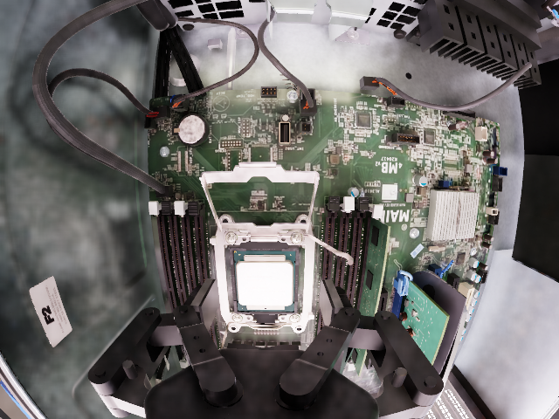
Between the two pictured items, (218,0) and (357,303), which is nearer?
(218,0)

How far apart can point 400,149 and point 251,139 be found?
4.38 inches

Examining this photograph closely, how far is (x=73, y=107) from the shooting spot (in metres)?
0.085

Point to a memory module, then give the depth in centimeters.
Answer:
(373, 282), 16.0 centimeters

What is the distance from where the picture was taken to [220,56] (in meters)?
0.160

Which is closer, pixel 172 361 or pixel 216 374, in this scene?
pixel 216 374

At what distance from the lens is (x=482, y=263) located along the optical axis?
18.1 cm

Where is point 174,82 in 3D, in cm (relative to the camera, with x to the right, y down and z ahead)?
(-8.3, -10.0, 16.2)

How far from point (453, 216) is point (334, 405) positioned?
0.170 m

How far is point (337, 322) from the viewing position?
10.7cm

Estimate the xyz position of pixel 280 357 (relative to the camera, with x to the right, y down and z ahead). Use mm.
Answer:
(1, 60, 86)

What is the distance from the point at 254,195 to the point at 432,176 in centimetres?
14.3

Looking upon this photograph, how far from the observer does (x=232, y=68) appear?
0.161 meters

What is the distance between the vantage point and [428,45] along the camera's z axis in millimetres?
111

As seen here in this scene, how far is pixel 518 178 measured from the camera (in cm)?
17.7

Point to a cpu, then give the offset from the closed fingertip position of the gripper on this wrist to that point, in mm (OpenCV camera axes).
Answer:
(276, 292), offset (5, 6, 16)

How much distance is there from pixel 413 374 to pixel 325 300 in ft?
0.252

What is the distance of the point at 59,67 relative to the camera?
6.8 centimetres
